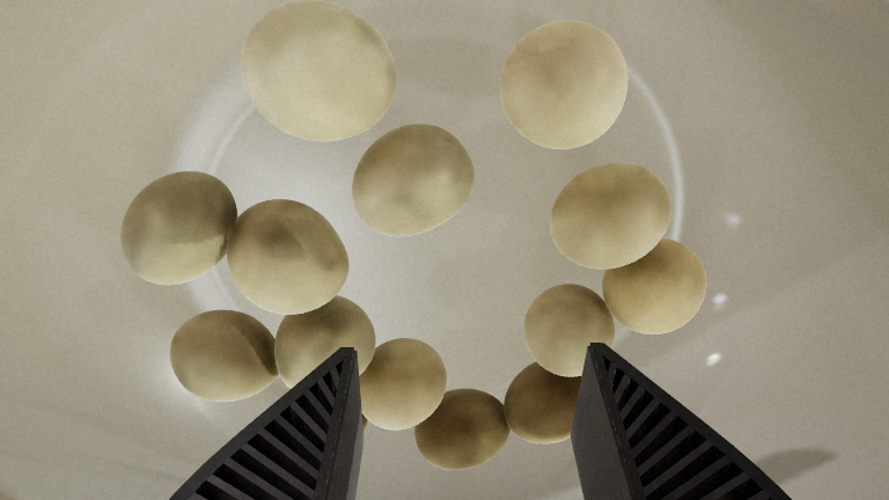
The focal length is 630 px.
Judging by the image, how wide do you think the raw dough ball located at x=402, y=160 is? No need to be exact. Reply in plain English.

Something like 3 cm.

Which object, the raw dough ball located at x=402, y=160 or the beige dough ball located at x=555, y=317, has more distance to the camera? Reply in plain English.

The beige dough ball is further.

